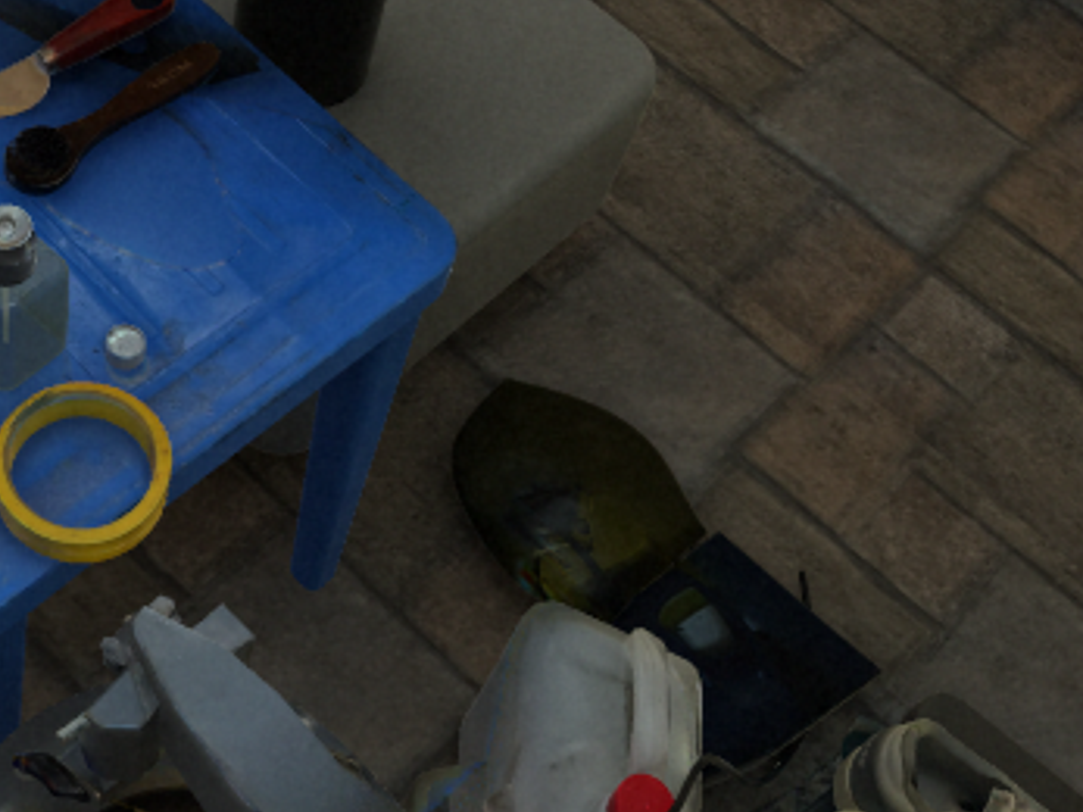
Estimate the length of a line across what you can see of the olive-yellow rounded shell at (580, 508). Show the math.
Physical size: about 23.2 cm
Edges: (480, 401), (649, 583)
Size in the image = sqrt((649 - 480)^2 + (583 - 401)^2) = 248 px
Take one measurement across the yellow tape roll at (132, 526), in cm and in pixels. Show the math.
Physical size: about 10.5 cm
Edges: (81, 381), (81, 562)
Size in the image = 562 - 381 = 181 px
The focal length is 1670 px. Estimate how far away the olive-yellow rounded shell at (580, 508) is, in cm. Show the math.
Distance from the camera = focal length * physical size / size in the image = 1670 * 23.2 / 248 = 156.2 cm
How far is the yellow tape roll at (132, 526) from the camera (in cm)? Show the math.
Distance from the camera = focal length * physical size / size in the image = 1670 * 10.5 / 181 = 96.9 cm
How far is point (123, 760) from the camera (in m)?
0.798
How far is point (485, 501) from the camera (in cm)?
153.5
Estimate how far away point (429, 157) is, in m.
1.488
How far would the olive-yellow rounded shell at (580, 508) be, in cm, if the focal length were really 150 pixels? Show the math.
Distance from the camera = focal length * physical size / size in the image = 150 * 23.2 / 248 = 14.0 cm
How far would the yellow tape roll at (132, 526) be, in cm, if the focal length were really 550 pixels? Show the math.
Distance from the camera = focal length * physical size / size in the image = 550 * 10.5 / 181 = 31.9 cm
